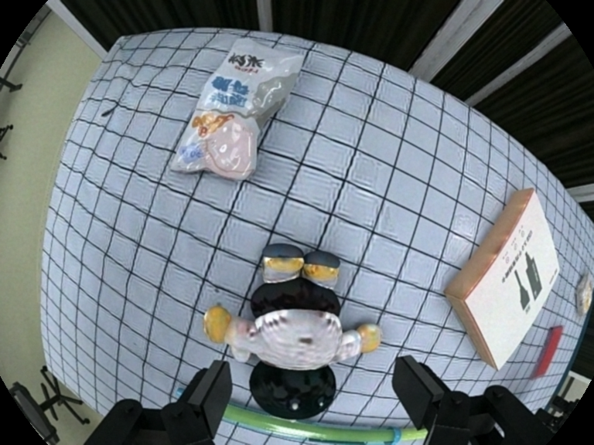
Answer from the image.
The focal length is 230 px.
Input: In this picture, how far from the camera is point column 434, row 174?
A. 16 cm B. 34 cm C. 11 cm D. 24 cm
Output: D.
Input: Tell me how far it is between the white snack bag at column 241, row 103 and point column 434, row 174.
A. 34 cm B. 23 cm
Output: B.
Input: Check which of the white snack bag at column 241, row 103 and point column 535, row 181 is farther from the camera.
A. point column 535, row 181 B. the white snack bag at column 241, row 103
Output: A.
Input: Check whether point column 239, row 374 lies at a greater depth than point column 332, row 274.
A. No B. Yes
Output: B.
